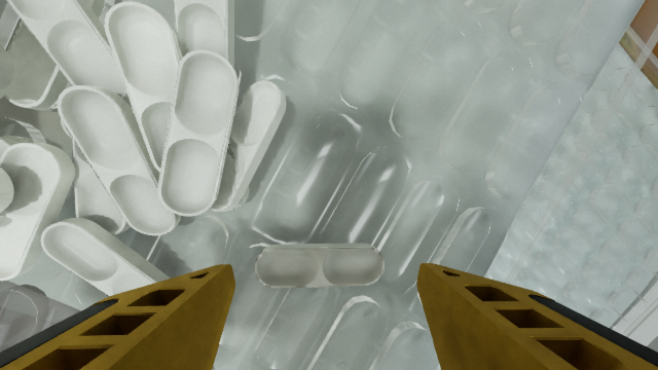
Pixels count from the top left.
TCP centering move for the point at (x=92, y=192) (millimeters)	left 107, up 31
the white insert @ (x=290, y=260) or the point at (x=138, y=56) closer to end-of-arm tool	white insert @ (x=290, y=260)
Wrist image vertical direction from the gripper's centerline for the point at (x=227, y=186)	up
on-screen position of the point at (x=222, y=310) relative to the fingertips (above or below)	below
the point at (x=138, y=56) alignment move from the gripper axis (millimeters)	left 70, up 86
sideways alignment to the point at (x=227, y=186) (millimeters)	left 47
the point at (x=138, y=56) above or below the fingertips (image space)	above
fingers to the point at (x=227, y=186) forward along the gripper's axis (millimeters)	20
